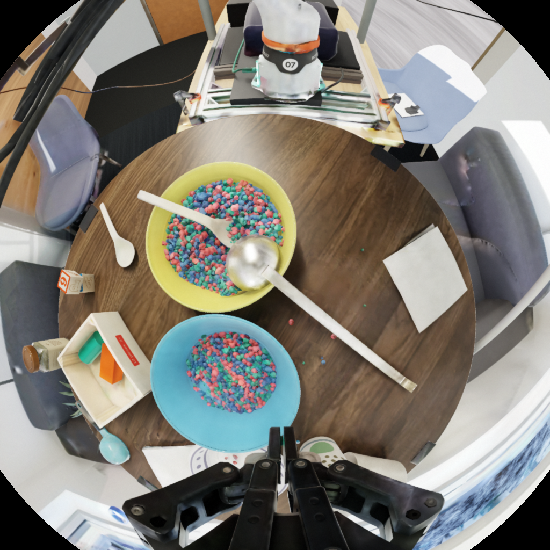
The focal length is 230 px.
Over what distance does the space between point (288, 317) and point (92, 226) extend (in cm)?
37.0

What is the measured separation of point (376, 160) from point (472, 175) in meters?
1.029

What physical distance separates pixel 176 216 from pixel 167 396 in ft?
0.746

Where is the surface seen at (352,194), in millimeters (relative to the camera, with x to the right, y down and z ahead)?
(112, -118, 312)

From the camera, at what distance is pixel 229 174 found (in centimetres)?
26.5

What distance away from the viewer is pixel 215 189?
27.4cm

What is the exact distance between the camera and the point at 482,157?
697 mm

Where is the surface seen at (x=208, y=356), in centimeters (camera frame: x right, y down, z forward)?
(-8.9, 10.9, 28.8)

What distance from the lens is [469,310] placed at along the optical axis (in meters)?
0.292

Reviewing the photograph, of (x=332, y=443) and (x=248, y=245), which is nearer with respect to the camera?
(x=248, y=245)

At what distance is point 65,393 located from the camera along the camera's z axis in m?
0.565

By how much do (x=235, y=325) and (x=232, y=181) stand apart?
0.174 meters

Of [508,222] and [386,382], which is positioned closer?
[386,382]

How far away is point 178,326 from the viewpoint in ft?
0.765

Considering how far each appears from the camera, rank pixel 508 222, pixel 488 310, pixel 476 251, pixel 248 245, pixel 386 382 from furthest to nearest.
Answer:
pixel 476 251
pixel 488 310
pixel 508 222
pixel 386 382
pixel 248 245

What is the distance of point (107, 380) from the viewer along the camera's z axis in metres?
0.263

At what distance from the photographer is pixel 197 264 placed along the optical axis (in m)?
0.277
